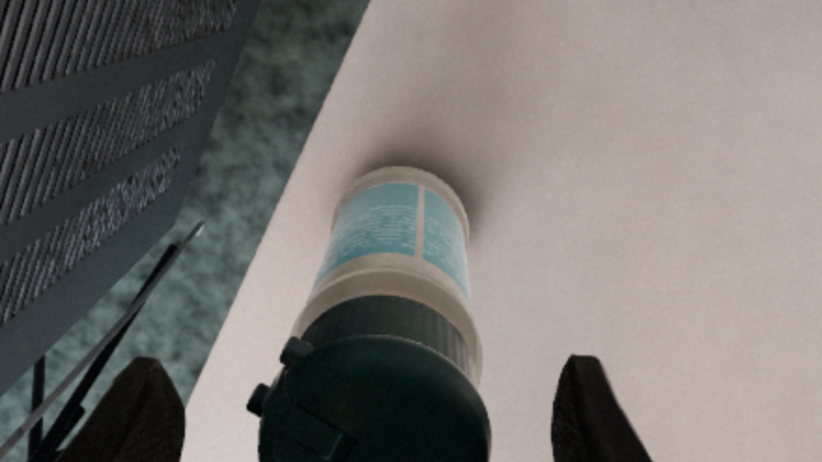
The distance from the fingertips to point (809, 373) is 15.8 cm.
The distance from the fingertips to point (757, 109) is 13.3 cm.
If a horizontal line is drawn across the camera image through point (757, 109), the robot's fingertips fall below it.
